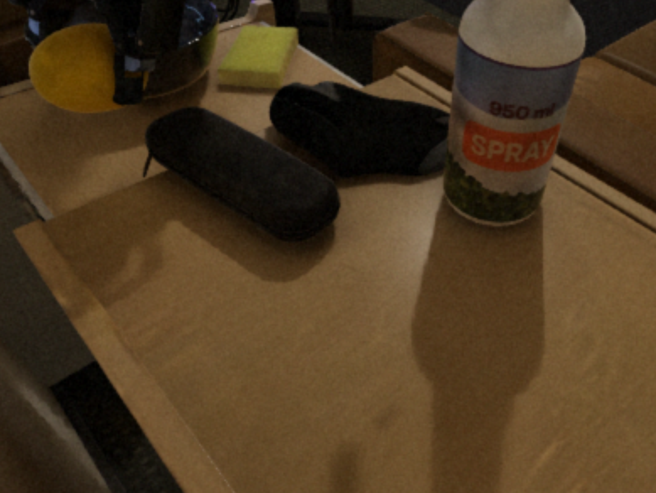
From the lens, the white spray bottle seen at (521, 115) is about 33.7 cm away.
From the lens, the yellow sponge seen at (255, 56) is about 64.8 cm away.
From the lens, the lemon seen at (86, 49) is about 41.9 cm away.
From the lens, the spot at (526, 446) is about 29.8 cm away.
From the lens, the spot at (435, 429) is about 31.1 cm away.
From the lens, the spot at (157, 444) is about 32.1 cm away.
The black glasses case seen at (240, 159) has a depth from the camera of 43.1 cm.
